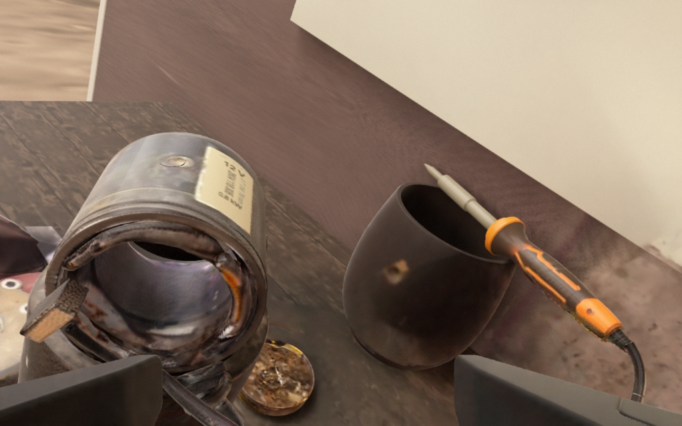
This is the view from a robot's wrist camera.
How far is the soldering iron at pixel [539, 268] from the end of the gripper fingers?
34.7 centimeters
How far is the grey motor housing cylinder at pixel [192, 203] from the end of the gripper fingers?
10.7 centimeters
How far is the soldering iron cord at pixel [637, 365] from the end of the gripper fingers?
32.6 centimeters
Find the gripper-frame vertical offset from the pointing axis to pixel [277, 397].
down: 13.6 centimeters
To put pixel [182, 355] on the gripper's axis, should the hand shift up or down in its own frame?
down
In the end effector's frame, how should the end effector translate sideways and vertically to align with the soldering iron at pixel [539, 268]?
right: 17.0 centimeters and down: 2.9 centimeters
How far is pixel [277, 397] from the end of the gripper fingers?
33.1 centimeters
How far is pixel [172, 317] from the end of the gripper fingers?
15.1 centimeters
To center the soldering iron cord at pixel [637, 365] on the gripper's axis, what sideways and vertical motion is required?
right: 21.1 centimeters and down: 8.5 centimeters
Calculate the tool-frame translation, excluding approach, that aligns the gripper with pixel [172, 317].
left: 7.3 centimeters and down: 2.3 centimeters
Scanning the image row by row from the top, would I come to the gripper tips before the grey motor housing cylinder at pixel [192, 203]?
no
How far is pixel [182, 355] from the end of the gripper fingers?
14.2 centimeters
